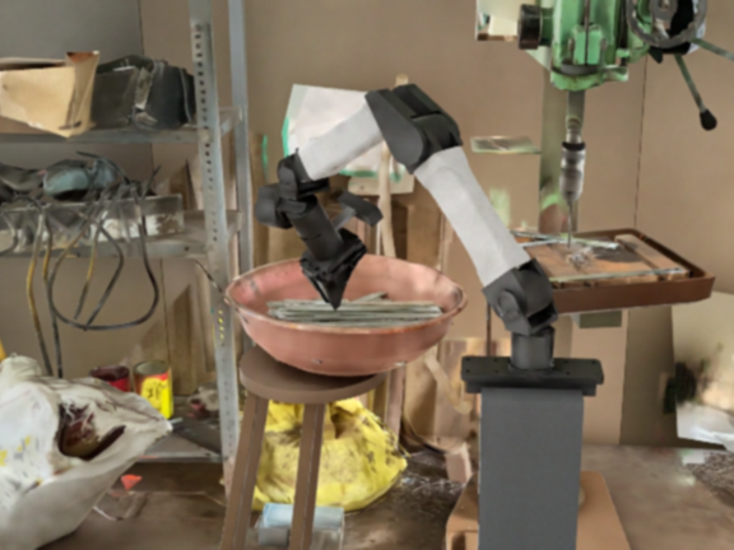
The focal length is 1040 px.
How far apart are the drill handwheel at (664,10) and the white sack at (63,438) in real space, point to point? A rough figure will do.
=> I get 1.6 metres.
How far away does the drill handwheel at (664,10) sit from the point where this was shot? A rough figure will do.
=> About 1.8 metres from the camera.
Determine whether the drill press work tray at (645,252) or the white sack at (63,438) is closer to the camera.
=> The drill press work tray is nearer the lens.
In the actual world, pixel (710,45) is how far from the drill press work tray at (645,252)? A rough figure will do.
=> Somewhere around 0.4 metres.
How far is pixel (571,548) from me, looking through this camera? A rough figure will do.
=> About 1.5 metres from the camera.
